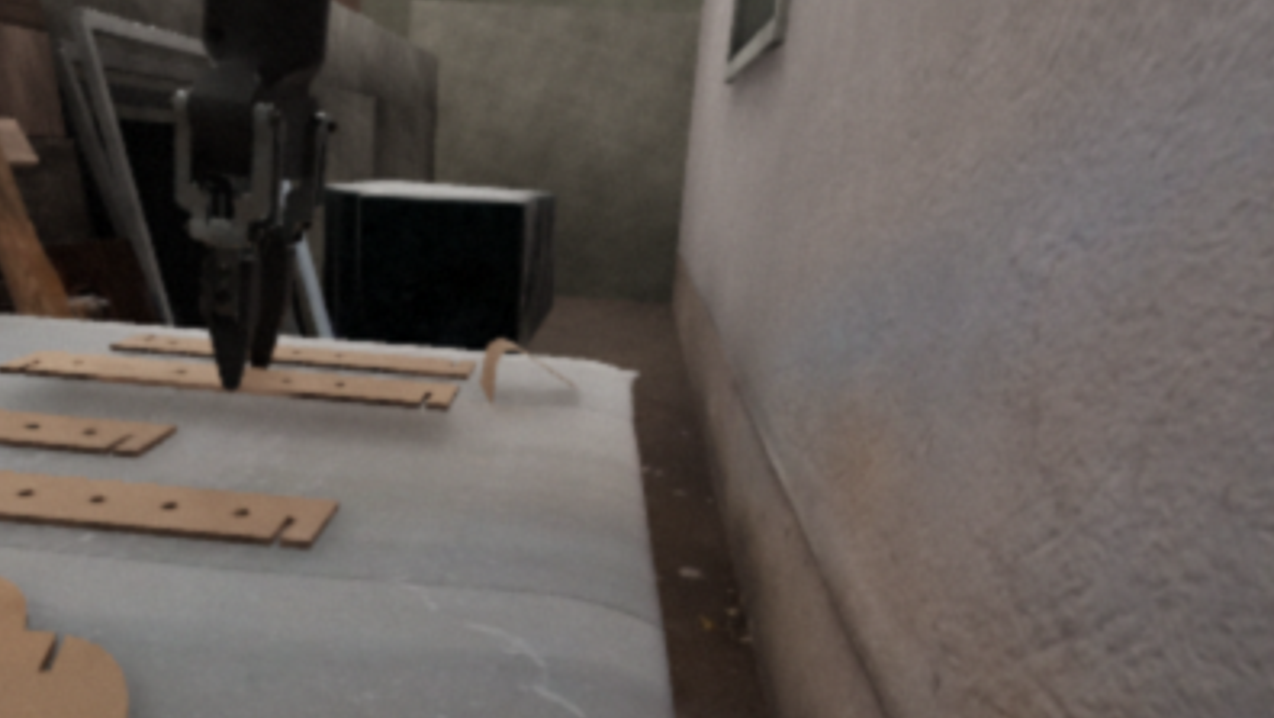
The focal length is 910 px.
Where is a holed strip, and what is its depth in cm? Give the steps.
Pixel: (75, 365)
Endpoints: (6, 360), (453, 398)
Span in the image = √((453 − 6)² + (398 − 360)²) = 449 px
True span ≈ 20.4 cm
Distance = focal length × true span / span in the image = 910 × 20.4 / 449 = 41.3 cm
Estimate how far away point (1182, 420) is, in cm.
46.1
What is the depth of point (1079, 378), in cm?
56.6
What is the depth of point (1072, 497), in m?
0.561
